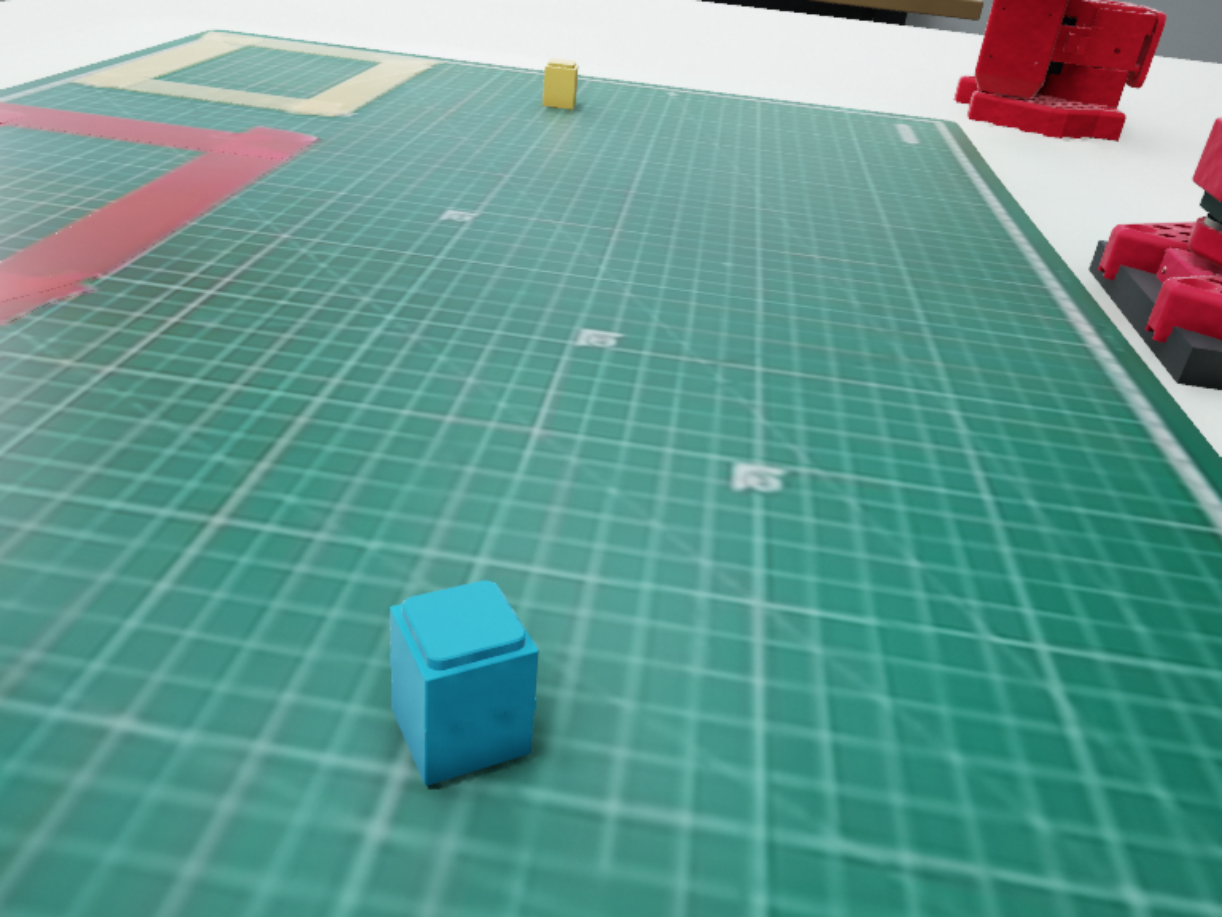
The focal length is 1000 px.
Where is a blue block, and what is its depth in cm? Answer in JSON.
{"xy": [484, 674], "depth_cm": 13.1}
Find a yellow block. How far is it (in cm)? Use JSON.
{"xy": [565, 97], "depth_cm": 51.0}
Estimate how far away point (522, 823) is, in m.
0.134
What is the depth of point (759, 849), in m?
0.134
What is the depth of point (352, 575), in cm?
17.5
